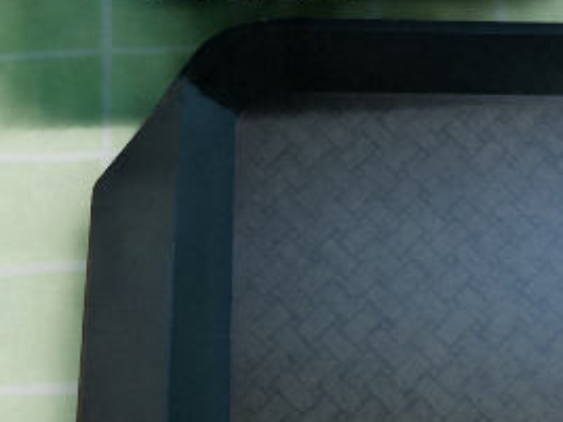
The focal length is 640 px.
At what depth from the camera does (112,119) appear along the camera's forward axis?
229mm

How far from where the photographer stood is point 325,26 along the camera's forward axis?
225 mm

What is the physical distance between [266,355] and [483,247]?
0.081m

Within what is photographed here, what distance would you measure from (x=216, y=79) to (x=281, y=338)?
0.296 ft

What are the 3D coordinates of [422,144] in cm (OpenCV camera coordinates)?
(4.9, -2.2, 22.7)

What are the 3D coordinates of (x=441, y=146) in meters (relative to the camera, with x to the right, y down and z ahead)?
(0.055, -0.022, 0.227)

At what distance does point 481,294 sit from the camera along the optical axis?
8.32 inches

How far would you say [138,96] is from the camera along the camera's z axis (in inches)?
9.14

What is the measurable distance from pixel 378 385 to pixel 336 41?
0.381 feet

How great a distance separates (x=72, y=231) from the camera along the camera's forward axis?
215 mm

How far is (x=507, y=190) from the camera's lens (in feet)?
0.732

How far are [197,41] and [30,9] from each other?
62 mm

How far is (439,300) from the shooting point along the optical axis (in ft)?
0.689

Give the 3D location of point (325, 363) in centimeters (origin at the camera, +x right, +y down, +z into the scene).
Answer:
(1.4, 4.9, 20.2)

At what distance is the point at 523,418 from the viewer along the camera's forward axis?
19.9cm

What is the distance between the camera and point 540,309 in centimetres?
21.1
